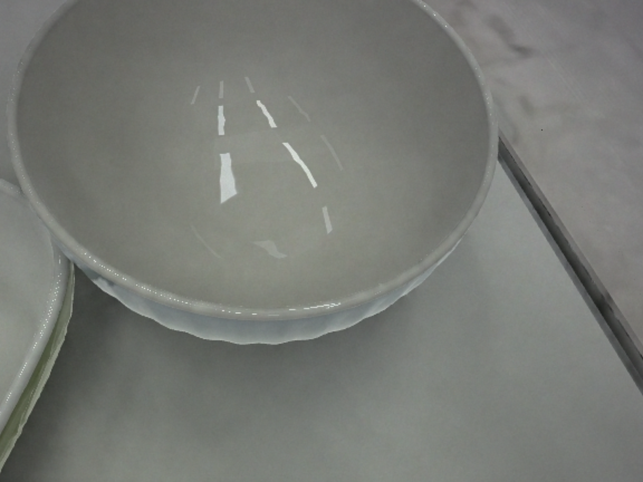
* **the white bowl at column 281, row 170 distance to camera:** 17.9 cm.
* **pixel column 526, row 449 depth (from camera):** 15.7 cm.
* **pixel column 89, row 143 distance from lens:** 14.5 cm.
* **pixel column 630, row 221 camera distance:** 19.5 cm.
